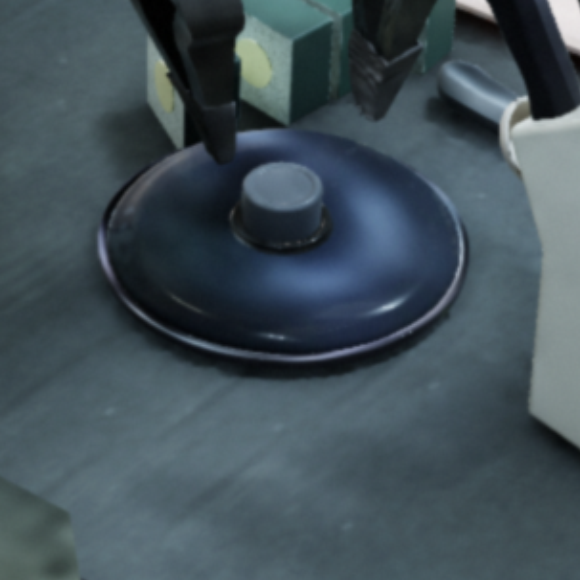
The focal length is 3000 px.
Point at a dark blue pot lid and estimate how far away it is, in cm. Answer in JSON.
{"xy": [295, 226], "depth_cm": 96.8}
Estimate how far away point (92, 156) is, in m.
1.030
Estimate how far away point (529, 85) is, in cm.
86.8
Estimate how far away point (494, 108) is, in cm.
104.5
